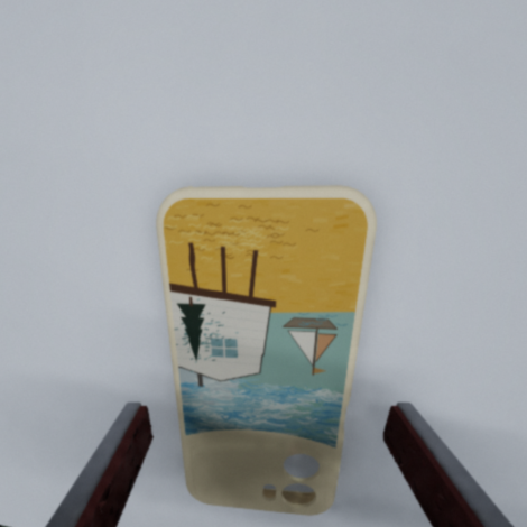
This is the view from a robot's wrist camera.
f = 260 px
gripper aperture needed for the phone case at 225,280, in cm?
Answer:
Approx. 7.9 cm.
